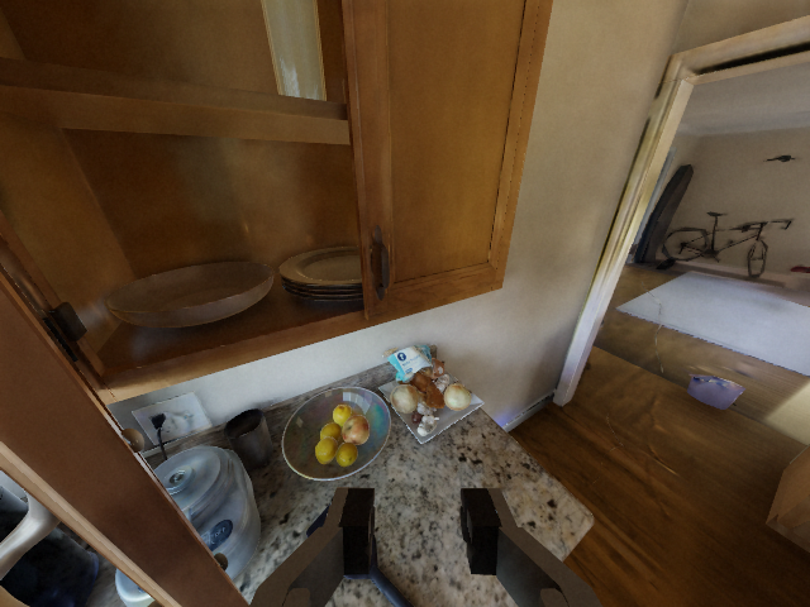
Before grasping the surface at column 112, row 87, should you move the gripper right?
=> No
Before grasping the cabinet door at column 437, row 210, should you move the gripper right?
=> Yes
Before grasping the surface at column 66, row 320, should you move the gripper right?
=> No
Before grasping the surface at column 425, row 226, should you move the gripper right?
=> Yes
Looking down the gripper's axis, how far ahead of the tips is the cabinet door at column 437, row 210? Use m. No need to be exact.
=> ~0.37 metres
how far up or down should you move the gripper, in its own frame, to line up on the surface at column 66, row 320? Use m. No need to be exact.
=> Up by 0.04 metres
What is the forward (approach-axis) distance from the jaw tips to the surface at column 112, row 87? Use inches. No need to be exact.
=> ~7 inches
